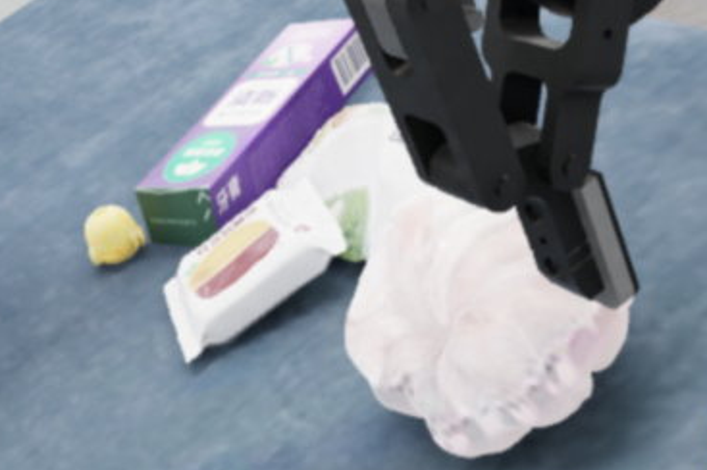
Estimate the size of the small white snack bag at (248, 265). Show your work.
Actual span ≈ 9.9 cm
Opposite edges: (173, 322), (327, 208)
Span in pixels = √((327 - 173)² + (322 - 208)²) = 192 px
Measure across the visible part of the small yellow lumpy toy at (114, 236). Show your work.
Actual span ≈ 3.3 cm
Opposite edges: (108, 206), (120, 261)
Span in pixels = √((120 - 108)² + (261 - 206)²) = 56 px
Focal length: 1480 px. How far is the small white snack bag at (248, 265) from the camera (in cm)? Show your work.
Depth = focal length · actual span / span in pixels = 1480 · 9.9 / 192 = 76.3 cm
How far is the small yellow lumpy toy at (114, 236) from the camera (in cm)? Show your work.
Depth = focal length · actual span / span in pixels = 1480 · 3.3 / 56 = 87.2 cm
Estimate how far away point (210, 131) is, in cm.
86.4
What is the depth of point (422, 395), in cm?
56.1
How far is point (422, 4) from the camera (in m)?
0.295
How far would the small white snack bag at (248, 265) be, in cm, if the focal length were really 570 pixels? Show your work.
Depth = focal length · actual span / span in pixels = 570 · 9.9 / 192 = 29.4 cm
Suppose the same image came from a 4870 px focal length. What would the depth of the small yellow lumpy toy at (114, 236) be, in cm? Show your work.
Depth = focal length · actual span / span in pixels = 4870 · 3.3 / 56 = 287.0 cm
